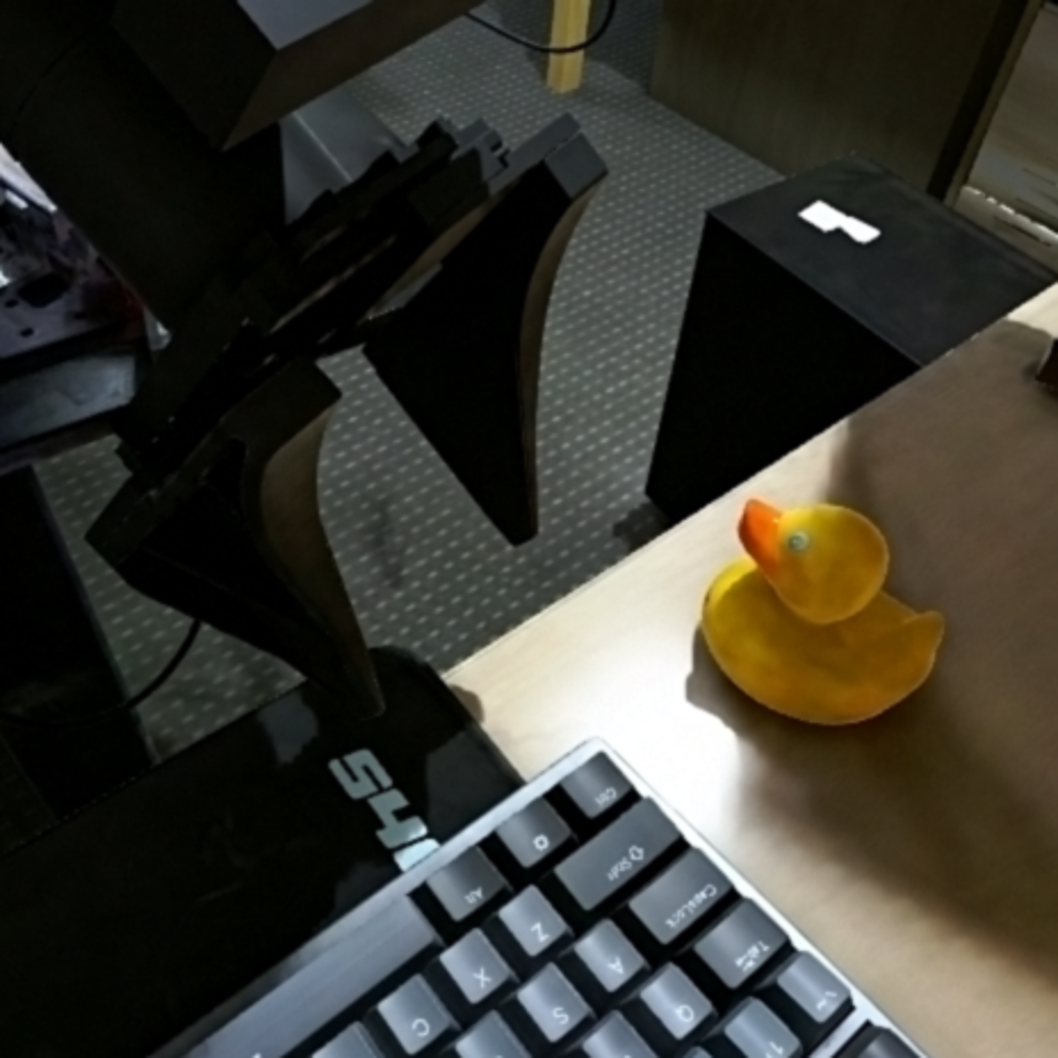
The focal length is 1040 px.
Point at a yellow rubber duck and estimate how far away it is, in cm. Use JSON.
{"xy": [824, 635], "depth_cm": 34.1}
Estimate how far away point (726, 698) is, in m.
0.35
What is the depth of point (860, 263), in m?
1.04
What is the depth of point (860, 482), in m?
0.42
